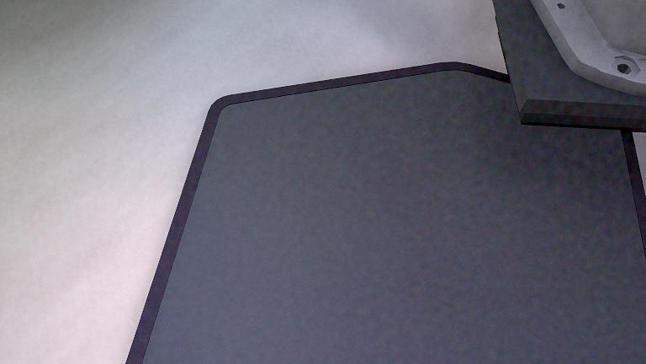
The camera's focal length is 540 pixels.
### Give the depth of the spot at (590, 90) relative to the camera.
31 cm

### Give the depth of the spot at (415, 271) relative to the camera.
36 cm

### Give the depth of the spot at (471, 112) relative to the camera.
43 cm

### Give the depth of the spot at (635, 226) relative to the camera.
39 cm

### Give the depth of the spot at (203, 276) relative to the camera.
34 cm

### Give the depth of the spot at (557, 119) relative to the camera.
42 cm

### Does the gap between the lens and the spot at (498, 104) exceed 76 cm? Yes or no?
no

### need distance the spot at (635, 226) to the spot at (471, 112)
15 cm

